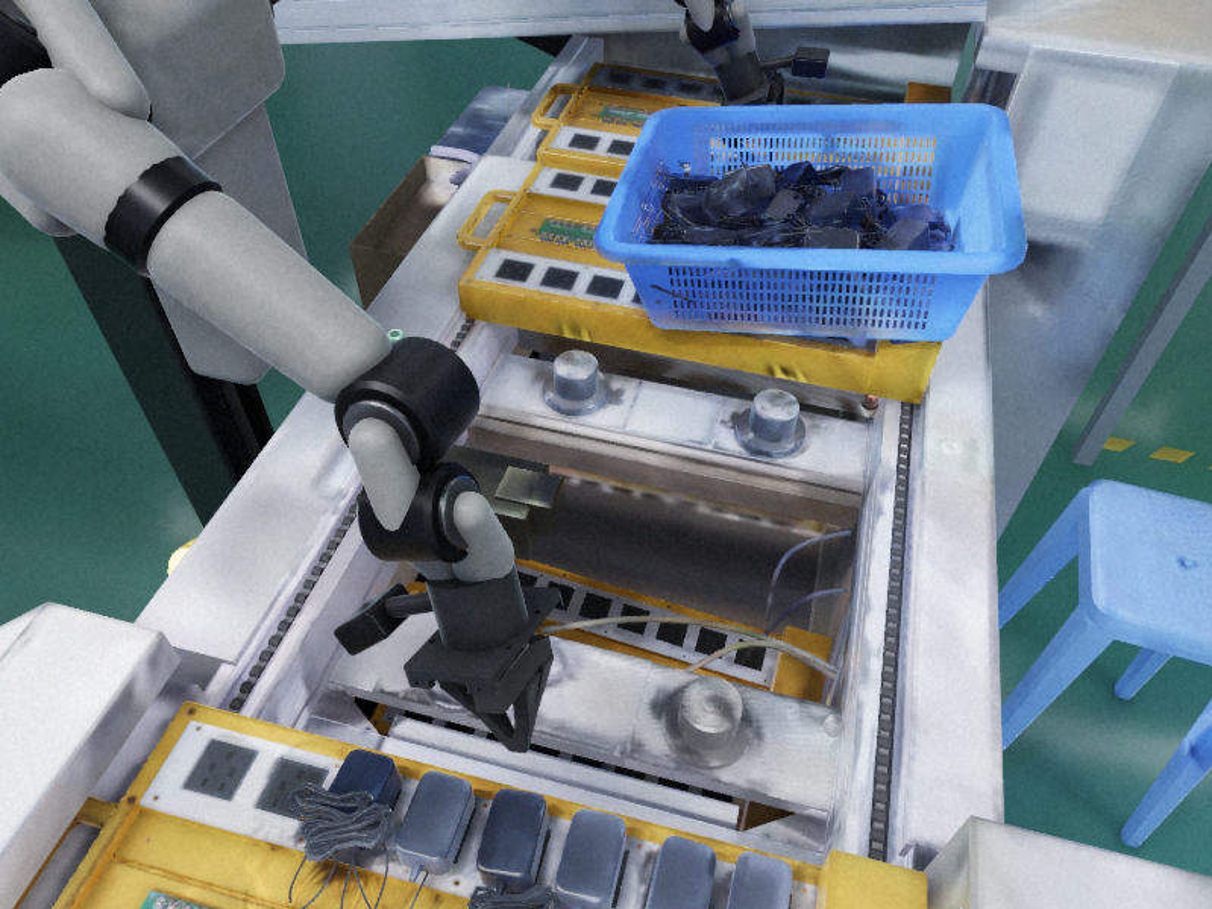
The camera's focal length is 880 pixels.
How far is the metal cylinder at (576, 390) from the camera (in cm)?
111.0
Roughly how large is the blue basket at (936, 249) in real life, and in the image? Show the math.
True size ≈ 42.0 cm
Edge pixels: (596, 228), (1023, 222)
Apparent size = sqrt((1023 - 596)^2 + (228 - 222)^2) = 427 px
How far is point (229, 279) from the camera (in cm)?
45.2
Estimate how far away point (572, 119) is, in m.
1.326
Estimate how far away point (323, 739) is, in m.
0.668
